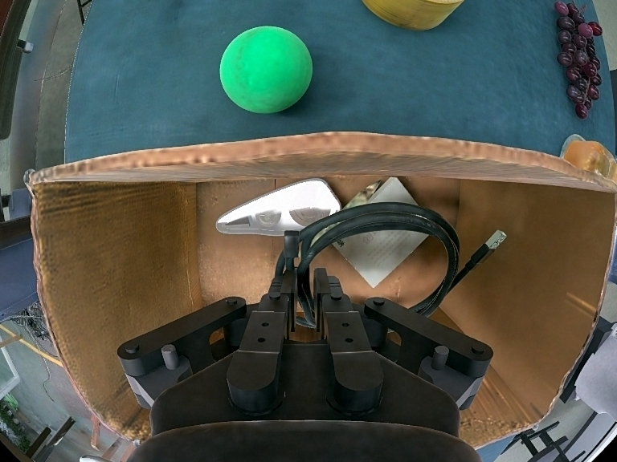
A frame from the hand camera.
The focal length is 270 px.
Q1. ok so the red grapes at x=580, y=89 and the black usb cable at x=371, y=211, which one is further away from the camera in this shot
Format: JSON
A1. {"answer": "red grapes"}

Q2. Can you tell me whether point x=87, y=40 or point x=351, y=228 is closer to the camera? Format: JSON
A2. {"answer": "point x=351, y=228"}

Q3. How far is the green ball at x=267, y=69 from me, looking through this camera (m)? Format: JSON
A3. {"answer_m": 0.14}

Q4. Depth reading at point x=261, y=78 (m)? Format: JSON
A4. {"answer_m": 0.14}

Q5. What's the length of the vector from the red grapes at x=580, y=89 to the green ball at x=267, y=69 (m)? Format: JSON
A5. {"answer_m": 0.34}

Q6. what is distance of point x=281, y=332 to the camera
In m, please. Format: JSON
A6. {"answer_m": 0.08}

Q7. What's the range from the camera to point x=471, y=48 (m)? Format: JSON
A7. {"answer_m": 0.18}

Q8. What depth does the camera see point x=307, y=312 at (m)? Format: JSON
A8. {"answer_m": 0.17}

